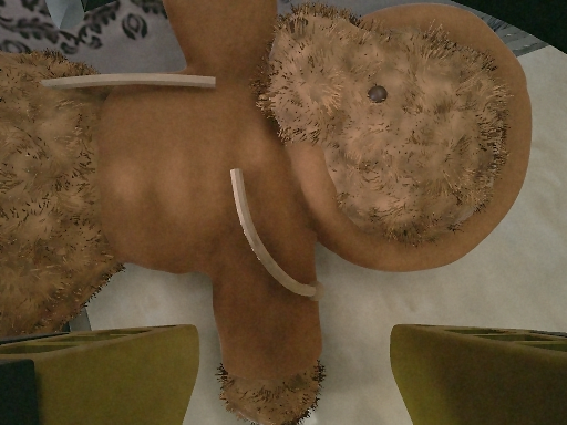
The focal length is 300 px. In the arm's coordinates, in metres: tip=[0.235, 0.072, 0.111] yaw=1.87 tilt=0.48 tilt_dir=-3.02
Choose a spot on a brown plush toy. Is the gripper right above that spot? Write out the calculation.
Brown plush toy: at (160, 173)
Going straight down, the gripper lands at: (286, 355)
Gap right in the image ≈ -0.047 m
Gap up in the image ≈ 0.059 m
Image right, in the arm's axes = (cos(yaw), sin(yaw)) = (cos(1.87), sin(1.87)) = (-0.295, 0.956)
Image up, in the arm's axes = (-sin(yaw), cos(yaw)) = (-0.956, -0.295)
Move = gap right * image right + gap up * image up = -0.047 * (-0.295, 0.956) + 0.059 * (-0.956, -0.295) = (-0.043, -0.062) m
Target = tip + move = (0.235, 0.072) + (-0.043, -0.062) = (0.192, 0.010) m
Distance to move = sqrt((-0.043)^2 + (-0.062)^2) = 0.075 m
Lined up (within 0.02 m)? 0.075 >= 0.02, so no
